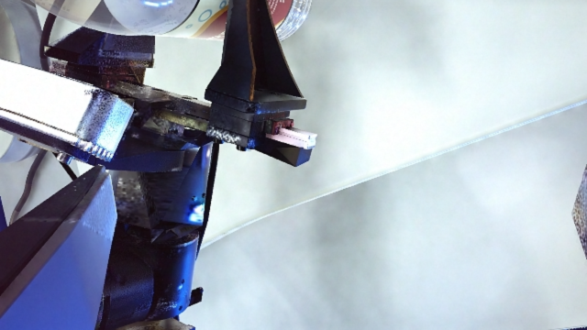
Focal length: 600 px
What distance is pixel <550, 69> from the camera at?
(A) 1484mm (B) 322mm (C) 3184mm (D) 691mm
(B)
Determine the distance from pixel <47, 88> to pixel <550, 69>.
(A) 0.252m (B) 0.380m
(A)
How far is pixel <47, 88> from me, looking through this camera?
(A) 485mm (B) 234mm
(B)
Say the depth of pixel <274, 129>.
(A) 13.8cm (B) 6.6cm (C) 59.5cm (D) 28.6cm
(D)
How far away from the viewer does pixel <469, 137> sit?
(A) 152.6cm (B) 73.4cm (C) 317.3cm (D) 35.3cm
(D)
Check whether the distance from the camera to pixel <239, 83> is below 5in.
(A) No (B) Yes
(A)
